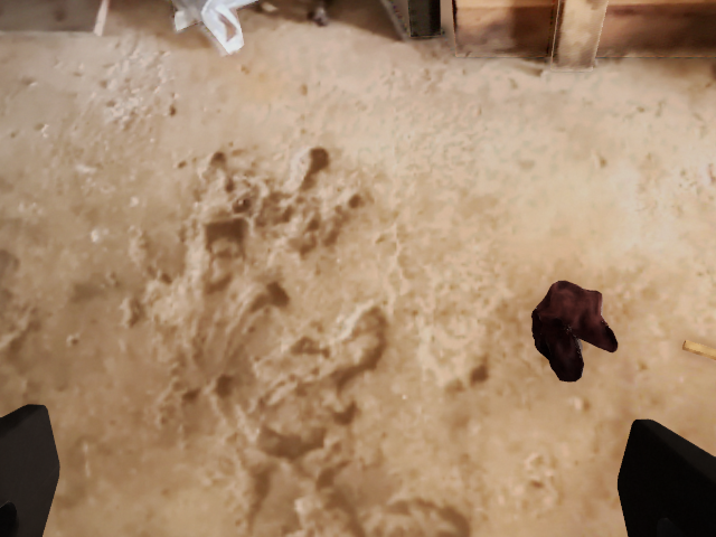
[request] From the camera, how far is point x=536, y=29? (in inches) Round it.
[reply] 33 inches
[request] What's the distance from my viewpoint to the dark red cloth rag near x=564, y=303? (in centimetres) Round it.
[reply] 74 centimetres
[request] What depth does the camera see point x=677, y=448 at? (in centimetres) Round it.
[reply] 10 centimetres
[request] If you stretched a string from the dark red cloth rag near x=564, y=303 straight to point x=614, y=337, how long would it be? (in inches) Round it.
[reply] 2 inches
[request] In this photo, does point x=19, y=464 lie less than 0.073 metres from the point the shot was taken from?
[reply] no
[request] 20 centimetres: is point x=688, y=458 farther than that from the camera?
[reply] no
